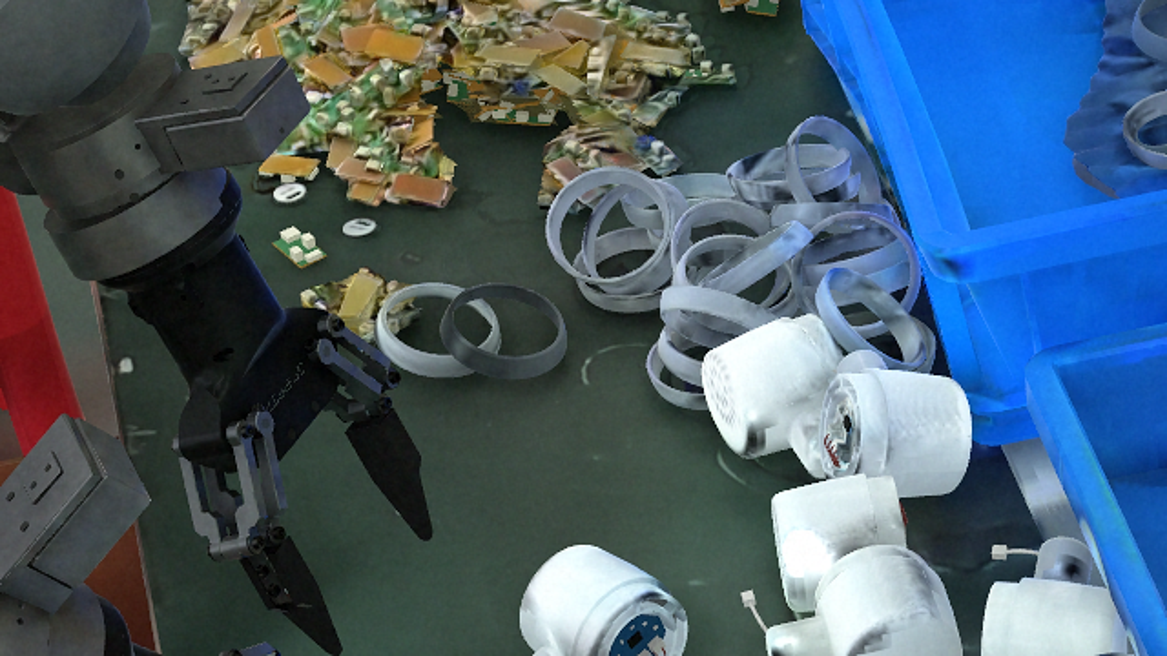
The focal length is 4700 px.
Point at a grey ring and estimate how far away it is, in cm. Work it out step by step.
Position in the image: (500, 365)
Endpoints: (439, 330), (564, 330)
Span in pixels = 564 - 439 = 125 px
Real span ≈ 6.1 cm
Distance from the camera = focal length * real span / span in pixels = 4700 * 6.1 / 125 = 229.4 cm
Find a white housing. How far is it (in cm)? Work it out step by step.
Position in the image: (777, 389)
Endpoints: (758, 457), (779, 319)
Span in pixels = sqrt((779 - 758)^2 + (457 - 319)^2) = 140 px
Real span ≈ 6.6 cm
Distance from the camera = focal length * real span / span in pixels = 4700 * 6.6 / 140 = 221.6 cm
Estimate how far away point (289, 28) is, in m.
2.52
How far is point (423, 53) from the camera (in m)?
2.48
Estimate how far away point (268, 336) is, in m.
1.92
